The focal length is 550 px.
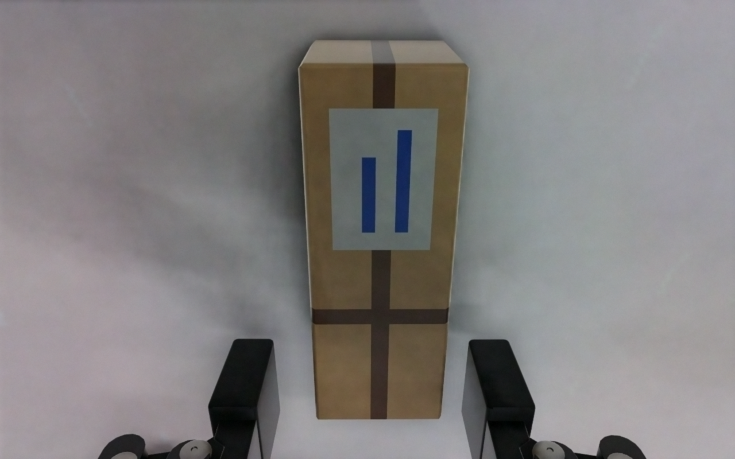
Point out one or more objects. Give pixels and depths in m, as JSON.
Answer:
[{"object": "parcel", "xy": [382, 225], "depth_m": 0.084}]

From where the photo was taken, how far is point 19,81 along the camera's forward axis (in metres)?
0.097

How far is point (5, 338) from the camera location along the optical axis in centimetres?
12.1

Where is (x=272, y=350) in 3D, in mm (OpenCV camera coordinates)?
(-18, 23, 103)

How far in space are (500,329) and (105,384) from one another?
91mm

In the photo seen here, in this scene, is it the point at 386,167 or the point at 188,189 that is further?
the point at 188,189

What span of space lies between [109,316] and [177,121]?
4.8 centimetres

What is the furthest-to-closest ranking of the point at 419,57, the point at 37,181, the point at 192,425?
the point at 192,425 → the point at 37,181 → the point at 419,57

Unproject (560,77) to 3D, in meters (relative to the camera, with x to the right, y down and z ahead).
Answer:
(0.034, -0.027, 0.097)

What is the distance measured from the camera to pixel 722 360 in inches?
4.95

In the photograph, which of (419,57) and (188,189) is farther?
(188,189)

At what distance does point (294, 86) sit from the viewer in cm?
9.8

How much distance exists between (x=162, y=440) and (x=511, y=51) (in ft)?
0.388

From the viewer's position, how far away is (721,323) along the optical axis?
12.1cm

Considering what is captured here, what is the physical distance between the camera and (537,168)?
0.105 metres

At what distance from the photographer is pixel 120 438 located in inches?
3.30

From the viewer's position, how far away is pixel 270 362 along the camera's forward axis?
0.101 meters
